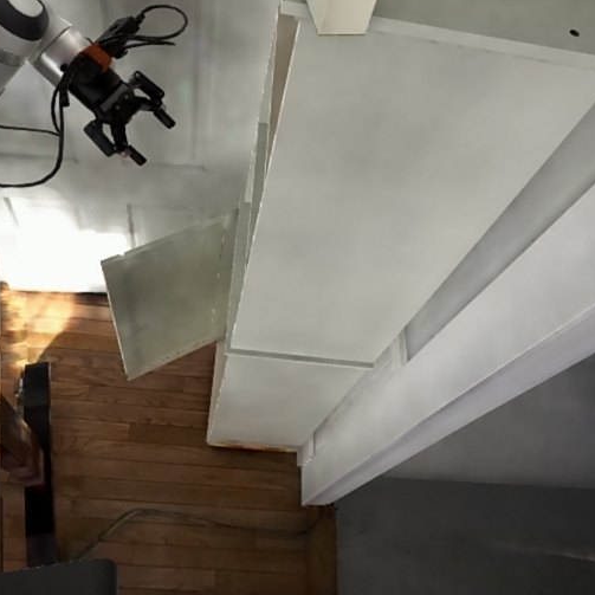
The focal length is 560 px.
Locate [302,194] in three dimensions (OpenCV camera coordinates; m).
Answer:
(0.005, -0.123, 0.670)

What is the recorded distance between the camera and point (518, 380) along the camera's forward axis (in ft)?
2.488

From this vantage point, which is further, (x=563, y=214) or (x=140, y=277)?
(x=140, y=277)

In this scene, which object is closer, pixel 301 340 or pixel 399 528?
pixel 301 340

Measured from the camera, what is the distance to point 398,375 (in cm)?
105.4

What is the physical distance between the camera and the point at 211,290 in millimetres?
1543

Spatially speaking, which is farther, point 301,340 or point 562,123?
point 301,340

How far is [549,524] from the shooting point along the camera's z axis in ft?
6.358

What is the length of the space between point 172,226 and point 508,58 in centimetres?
129.3

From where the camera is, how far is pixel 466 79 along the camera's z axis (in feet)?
1.686

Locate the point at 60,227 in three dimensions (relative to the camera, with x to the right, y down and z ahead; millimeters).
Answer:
(-697, -206, 1630)

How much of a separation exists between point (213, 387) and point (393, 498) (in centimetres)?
68.8

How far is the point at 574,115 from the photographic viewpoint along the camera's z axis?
21.60 inches

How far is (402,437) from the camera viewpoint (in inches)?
40.31

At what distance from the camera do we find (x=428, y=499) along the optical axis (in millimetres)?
1897

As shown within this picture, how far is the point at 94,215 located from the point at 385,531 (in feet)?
4.320

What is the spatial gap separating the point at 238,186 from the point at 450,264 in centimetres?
83.7
